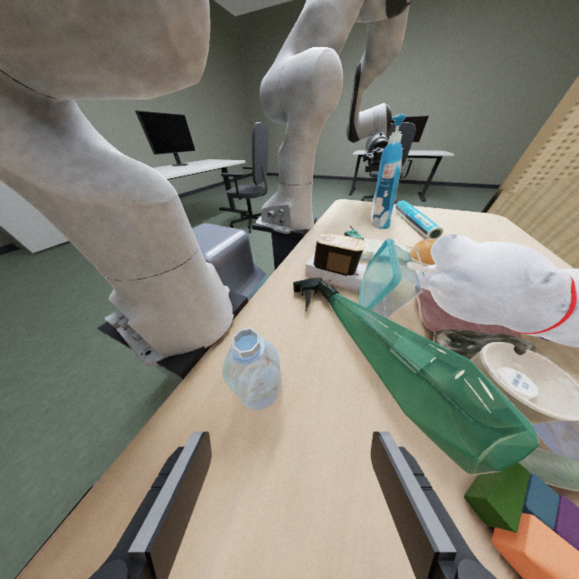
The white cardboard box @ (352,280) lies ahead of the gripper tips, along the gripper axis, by 28.7 centimeters.
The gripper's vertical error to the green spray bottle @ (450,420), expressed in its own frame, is 5.2 centimeters down.
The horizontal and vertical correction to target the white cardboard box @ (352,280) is 13.5 centimeters right and 3.8 centimeters up.
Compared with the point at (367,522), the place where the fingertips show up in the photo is higher.
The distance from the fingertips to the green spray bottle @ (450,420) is 16.5 centimeters.
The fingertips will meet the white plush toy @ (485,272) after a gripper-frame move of 25.2 centimeters right, 7.3 centimeters up and 14.3 centimeters forward.
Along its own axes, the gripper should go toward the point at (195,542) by 8.3 centimeters left and 15.0 centimeters down.
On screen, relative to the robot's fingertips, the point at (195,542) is lower.
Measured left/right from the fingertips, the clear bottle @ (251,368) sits 3.6 centimeters left.
